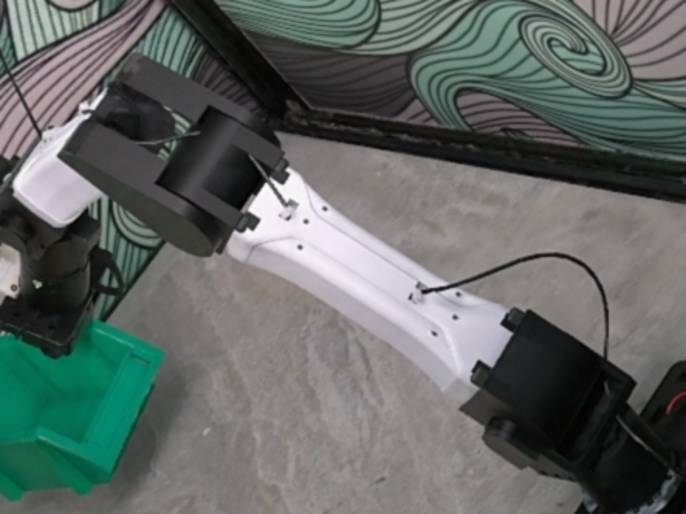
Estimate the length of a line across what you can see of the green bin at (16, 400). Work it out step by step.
Physical size ≈ 17.4 cm
Edges: (4, 496), (93, 319)
Size in the image = √((93 - 4)² + (496 - 319)²) = 198 px
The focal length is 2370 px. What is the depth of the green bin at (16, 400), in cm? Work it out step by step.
Distance from the camera = focal length × physical size / size in the image = 2370 × 17.4 / 198 = 208.3 cm
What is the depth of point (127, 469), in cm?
206.4
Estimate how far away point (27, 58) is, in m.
2.254
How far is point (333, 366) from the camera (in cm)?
197.6
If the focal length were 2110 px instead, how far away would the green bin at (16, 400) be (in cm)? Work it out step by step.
Distance from the camera = focal length × physical size / size in the image = 2110 × 17.4 / 198 = 185.4 cm
